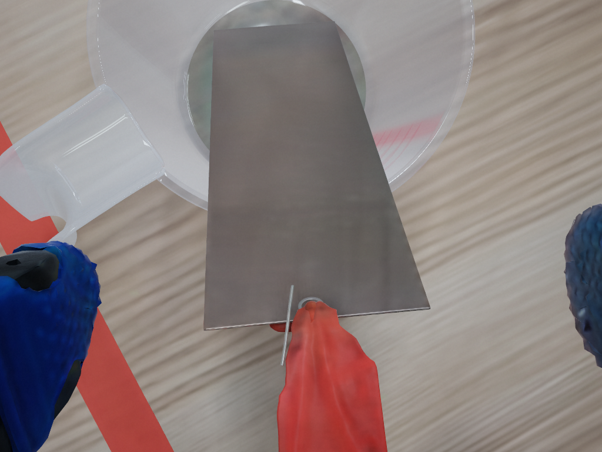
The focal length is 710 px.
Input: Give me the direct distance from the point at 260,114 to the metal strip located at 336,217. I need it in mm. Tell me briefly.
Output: Straight line: 55 millimeters.
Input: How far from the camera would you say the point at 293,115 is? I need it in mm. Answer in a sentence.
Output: The camera is 203 millimeters from the point at 293,115.
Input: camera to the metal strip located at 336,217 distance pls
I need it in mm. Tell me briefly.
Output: 163 millimeters or so.
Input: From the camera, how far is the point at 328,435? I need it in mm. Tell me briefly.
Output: Somewhere near 123 millimeters.
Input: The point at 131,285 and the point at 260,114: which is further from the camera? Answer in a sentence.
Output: The point at 131,285 is further.
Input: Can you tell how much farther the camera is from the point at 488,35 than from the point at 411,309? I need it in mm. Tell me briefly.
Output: By about 128 millimeters.
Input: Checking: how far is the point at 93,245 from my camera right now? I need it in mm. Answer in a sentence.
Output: I'd say 259 millimeters.
